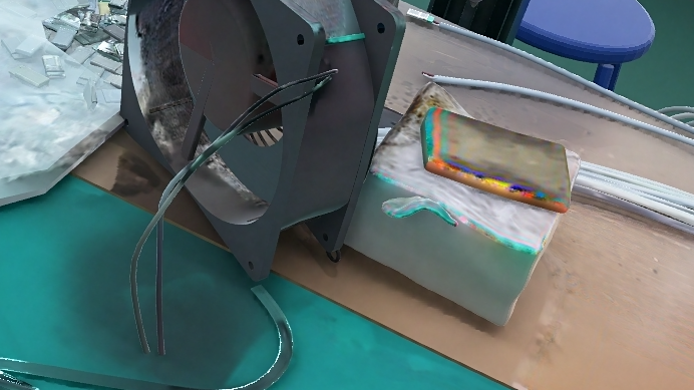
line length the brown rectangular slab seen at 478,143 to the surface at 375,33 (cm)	7.9
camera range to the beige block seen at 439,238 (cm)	36.5
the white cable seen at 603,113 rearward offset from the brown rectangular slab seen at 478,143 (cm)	16.6
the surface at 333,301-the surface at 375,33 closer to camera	surface at 375,33
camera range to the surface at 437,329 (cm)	37.9
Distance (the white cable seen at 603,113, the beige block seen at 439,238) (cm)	22.4
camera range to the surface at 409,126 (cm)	39.0
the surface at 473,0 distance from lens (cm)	41.1
